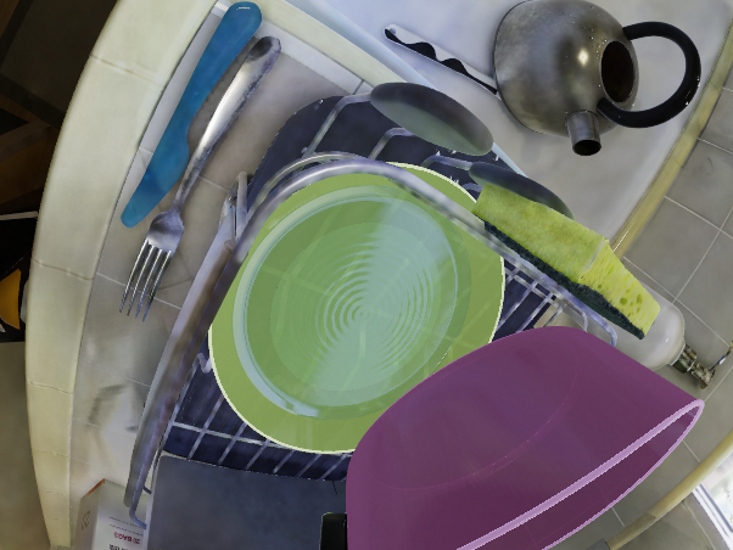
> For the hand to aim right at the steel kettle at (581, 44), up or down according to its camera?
up
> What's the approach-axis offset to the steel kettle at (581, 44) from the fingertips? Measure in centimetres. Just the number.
27.3
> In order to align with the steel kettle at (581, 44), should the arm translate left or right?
right
